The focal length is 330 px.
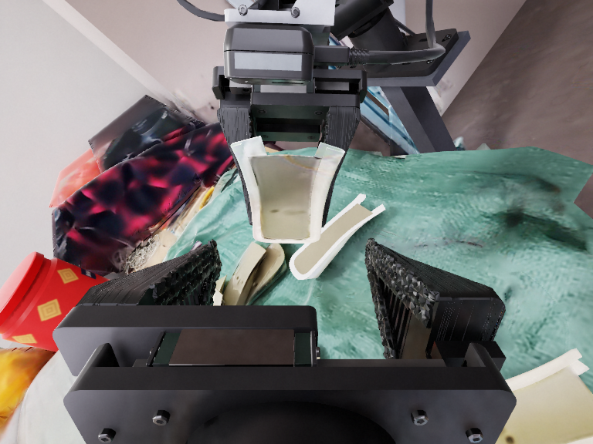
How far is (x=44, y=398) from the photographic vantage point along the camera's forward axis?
1.868 ft

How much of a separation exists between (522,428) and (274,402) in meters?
0.202

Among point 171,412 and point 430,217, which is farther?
point 430,217

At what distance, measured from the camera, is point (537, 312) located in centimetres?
22.6

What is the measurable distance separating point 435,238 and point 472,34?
1383 millimetres

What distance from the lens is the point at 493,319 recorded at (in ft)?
0.321

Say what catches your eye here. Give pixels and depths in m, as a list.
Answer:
- red canister (21, 272): 0.623 m

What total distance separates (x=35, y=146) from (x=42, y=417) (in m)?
0.750

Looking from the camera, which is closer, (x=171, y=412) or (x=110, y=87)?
(x=171, y=412)

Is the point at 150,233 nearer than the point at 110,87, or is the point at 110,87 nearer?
the point at 150,233

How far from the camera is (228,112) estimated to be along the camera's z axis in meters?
0.205

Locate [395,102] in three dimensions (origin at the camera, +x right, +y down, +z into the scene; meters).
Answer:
(0.164, -0.197, 0.539)

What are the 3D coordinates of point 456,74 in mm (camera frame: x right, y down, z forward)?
(654, -604, 1334)

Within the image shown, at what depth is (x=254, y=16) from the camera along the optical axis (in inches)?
5.94

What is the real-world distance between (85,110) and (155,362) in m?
1.145

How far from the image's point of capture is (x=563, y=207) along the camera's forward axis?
0.247m

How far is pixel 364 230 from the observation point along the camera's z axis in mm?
370

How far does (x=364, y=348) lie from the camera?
0.293m
